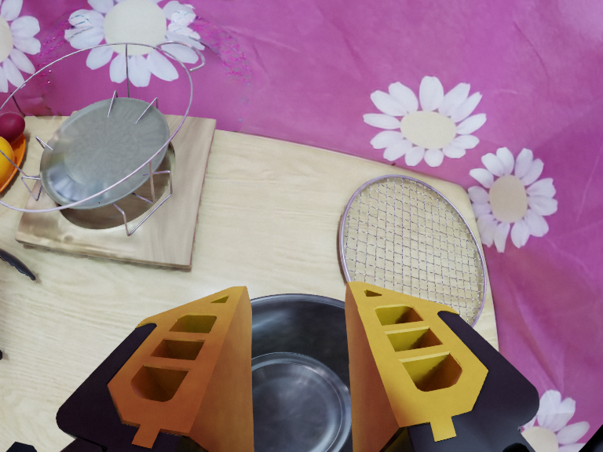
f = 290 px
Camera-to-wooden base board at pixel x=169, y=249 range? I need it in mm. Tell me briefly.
267 mm, roughly.
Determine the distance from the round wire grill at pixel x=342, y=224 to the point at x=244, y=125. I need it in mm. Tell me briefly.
206 mm
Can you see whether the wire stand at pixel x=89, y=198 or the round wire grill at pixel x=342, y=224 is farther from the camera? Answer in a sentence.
The round wire grill, it's more distant.
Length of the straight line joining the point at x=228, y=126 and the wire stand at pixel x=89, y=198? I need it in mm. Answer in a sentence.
It's about 278 mm.
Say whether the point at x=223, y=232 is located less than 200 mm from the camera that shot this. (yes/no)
No
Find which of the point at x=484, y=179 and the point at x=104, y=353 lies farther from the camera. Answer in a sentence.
That would be the point at x=484, y=179.
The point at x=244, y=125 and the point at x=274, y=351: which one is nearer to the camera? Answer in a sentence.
It's the point at x=274, y=351.
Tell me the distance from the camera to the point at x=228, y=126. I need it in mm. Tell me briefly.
Looks like 402 mm.
